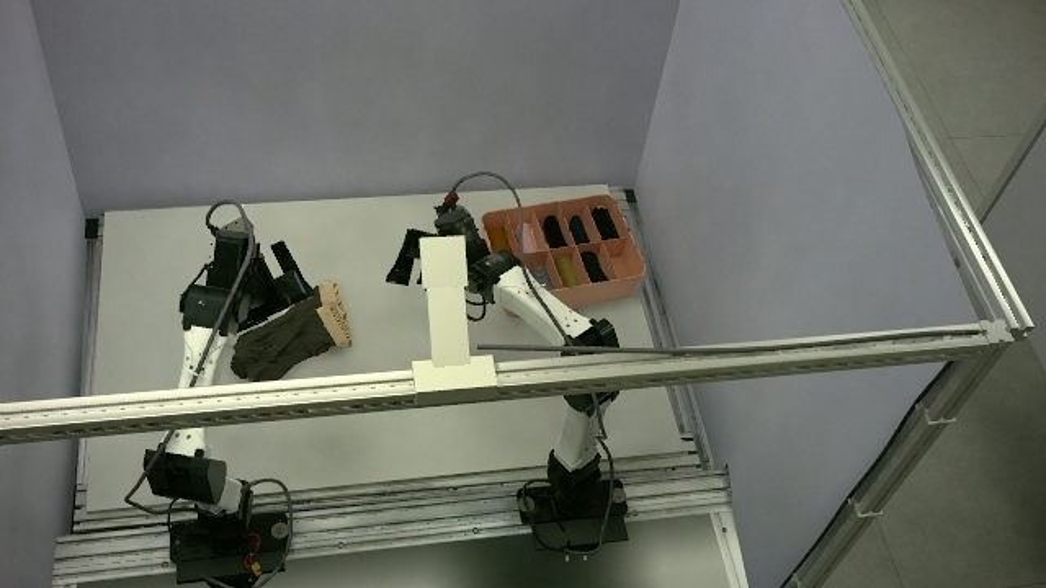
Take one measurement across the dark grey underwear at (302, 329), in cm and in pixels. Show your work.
True span ≈ 25.4 cm
Endpoints: (230, 363), (345, 310)
Span in pixels = √((345 - 230)² + (363 - 310)²) = 127 px
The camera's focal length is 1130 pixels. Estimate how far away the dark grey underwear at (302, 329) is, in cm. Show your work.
Distance from the camera = focal length × true span / span in pixels = 1130 × 25.4 / 127 = 226.0 cm
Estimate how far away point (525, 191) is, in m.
2.555
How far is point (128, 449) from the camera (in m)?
2.064
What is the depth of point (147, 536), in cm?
197.4
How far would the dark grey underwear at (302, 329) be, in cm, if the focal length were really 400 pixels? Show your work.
Distance from the camera = focal length × true span / span in pixels = 400 × 25.4 / 127 = 80.0 cm
